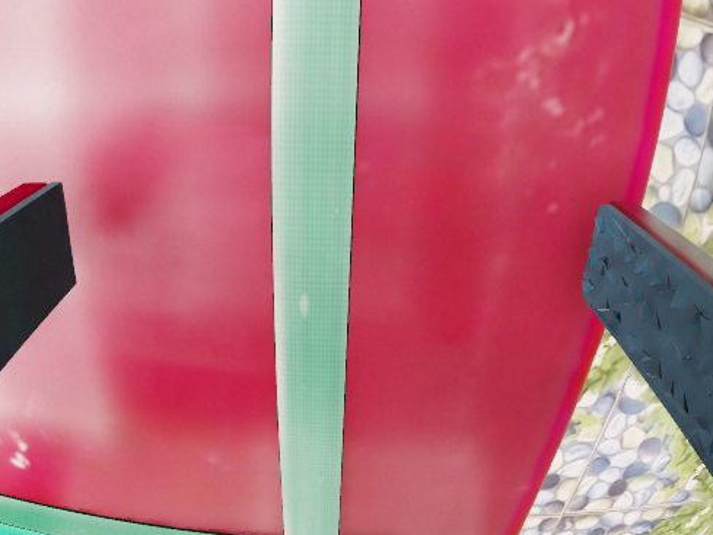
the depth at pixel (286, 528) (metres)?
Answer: 0.144 metres
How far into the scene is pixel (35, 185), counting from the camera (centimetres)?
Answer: 8.7 centimetres
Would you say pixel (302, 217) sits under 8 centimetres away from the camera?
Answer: No
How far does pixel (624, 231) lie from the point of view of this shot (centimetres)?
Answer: 8.3 centimetres
